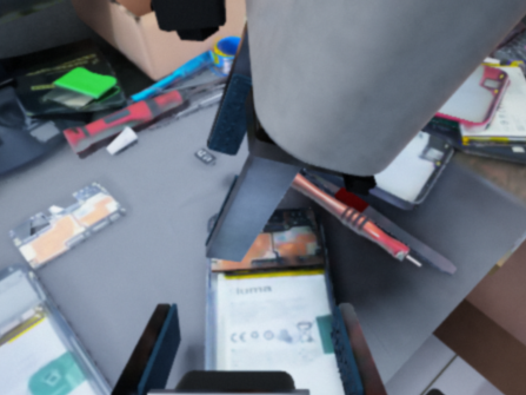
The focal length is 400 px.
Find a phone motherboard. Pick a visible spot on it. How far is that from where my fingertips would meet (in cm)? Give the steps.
Where the fingertips would meet: at (254, 322), depth ≈ 18.4 cm
Phone motherboard: at (92, 203), depth ≈ 26.8 cm
Forward = object depth − fingertip depth = 26.8 − 18.4 = 8.4 cm
Right of the fingertips ≈ -11.3 cm
Down from the fingertips ≈ -6.6 cm
Straight-line distance = √(forward² + right² + down²) = √(8.4² + (-11.3)² + (-6.6)²) = 15.6 cm
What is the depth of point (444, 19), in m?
0.07
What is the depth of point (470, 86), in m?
0.32
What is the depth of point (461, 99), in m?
0.31
